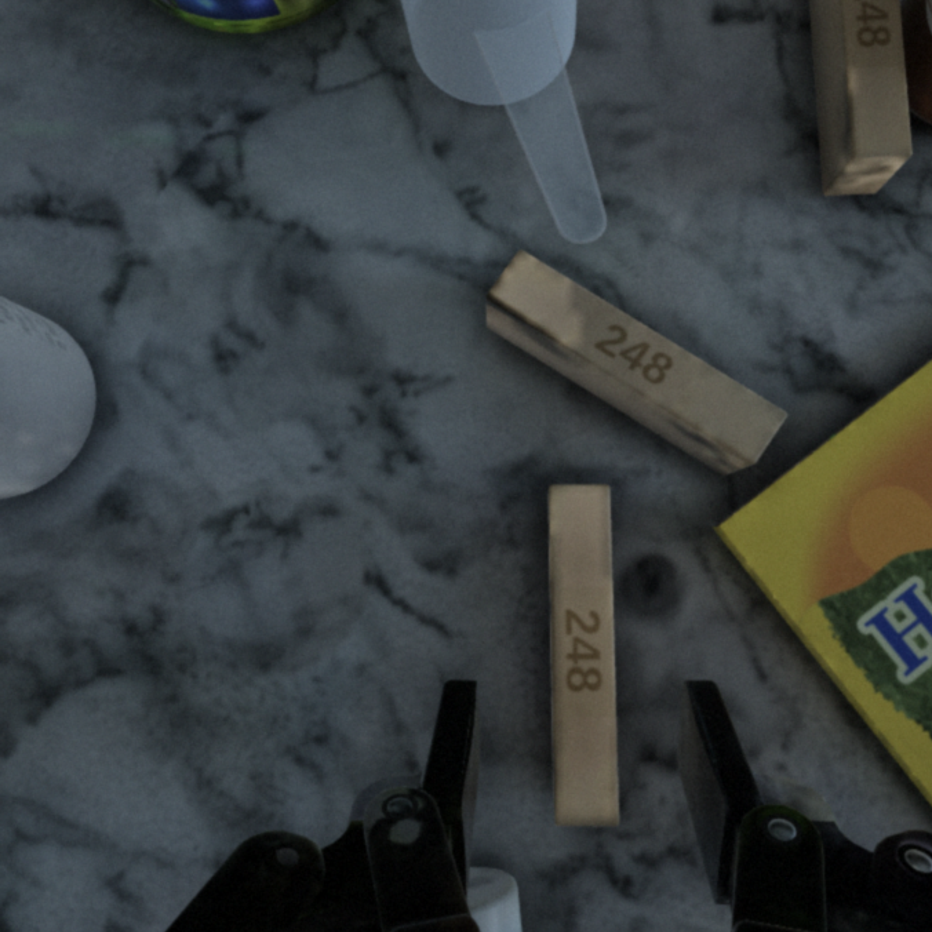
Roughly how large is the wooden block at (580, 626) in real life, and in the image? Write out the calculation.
True size: about 7.5 cm
Edges: (577, 484), (586, 825)
Size in pixels = sqrt((586 - 577)^2 + (825 - 484)^2) = 341 px
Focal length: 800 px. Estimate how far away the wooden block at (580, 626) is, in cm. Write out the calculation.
Distance from the camera = focal length * true size / size in pixels = 800 * 7.5 / 341 = 17.6 cm
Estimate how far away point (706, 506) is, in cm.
20.9
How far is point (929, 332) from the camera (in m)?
0.215
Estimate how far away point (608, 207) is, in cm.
22.1
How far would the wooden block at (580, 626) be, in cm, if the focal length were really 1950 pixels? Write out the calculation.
Distance from the camera = focal length * true size / size in pixels = 1950 * 7.5 / 341 = 42.9 cm
